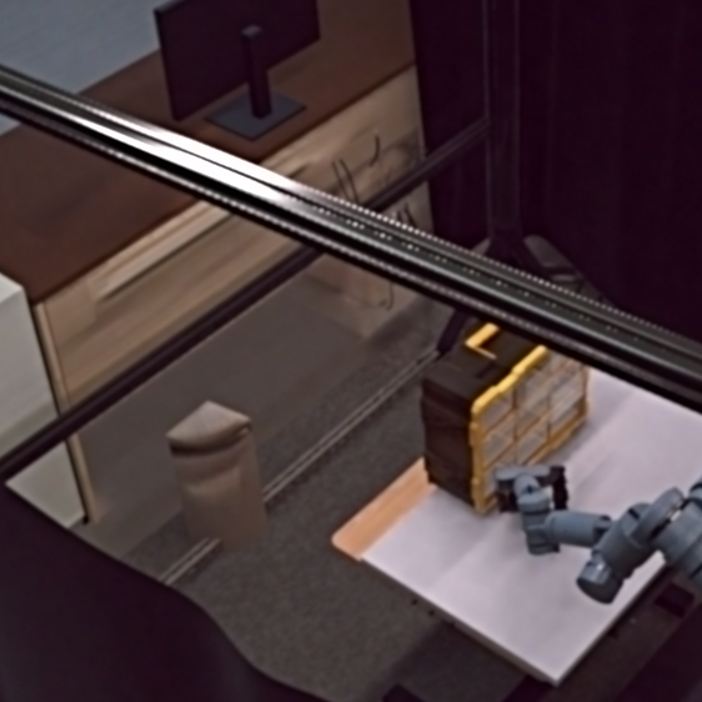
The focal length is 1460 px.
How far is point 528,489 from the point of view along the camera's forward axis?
284.2 centimetres

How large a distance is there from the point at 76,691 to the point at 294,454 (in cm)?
280.3

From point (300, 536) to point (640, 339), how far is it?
9.133ft

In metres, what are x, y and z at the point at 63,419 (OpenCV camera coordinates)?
(-0.653, 0.154, 3.314)

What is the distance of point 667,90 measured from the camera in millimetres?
3975

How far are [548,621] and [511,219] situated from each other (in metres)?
1.664

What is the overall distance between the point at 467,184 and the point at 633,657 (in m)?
1.720

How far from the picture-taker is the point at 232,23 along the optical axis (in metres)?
3.870

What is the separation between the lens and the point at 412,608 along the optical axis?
3.733 metres

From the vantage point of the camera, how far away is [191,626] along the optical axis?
114.3cm

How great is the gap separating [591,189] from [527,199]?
356mm

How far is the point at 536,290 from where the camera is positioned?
1289mm

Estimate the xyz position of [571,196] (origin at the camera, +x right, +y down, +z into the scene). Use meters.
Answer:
(0.699, -0.489, 4.610)

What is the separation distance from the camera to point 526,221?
484.2 centimetres

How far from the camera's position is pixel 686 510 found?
228.0 cm

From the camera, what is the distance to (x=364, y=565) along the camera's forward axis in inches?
121.08

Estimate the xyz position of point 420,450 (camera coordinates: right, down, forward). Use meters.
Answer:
(0.198, 0.282, 4.168)

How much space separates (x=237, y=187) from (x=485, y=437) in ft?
5.362
